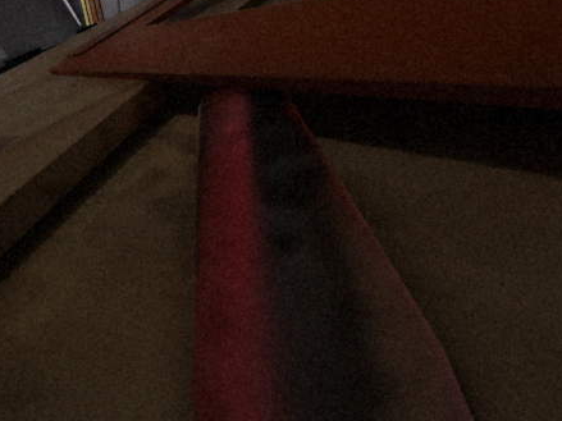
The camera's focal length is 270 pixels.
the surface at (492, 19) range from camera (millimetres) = 73
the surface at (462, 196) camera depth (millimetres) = 68
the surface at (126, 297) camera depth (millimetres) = 61
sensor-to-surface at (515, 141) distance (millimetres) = 78
